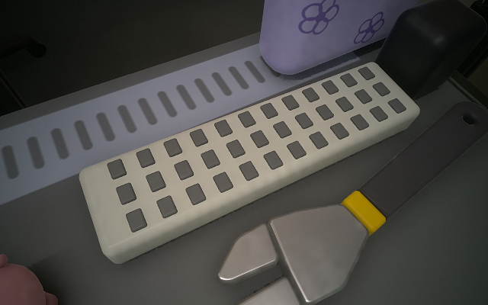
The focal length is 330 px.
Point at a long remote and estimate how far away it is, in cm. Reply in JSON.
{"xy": [301, 133], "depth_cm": 15.0}
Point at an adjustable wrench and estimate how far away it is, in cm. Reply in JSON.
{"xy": [330, 233], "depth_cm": 13.2}
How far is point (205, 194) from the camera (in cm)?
13.1
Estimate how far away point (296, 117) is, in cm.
15.3
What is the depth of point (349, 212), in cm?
13.8
